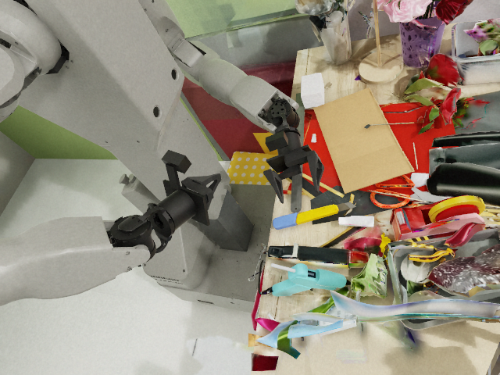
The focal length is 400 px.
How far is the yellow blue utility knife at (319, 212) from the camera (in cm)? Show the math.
True size ≈ 19.9 cm
Edge pixels: (272, 224), (353, 205)
Size in the image = √((353 - 272)² + (224 - 205)²) = 83 px
Distance from the camera = focal length × true size / size in the image = 400 × 19.9 / 83 = 95.9 cm
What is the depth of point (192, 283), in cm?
153.6
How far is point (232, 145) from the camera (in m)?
1.971
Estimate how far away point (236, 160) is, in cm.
197.1
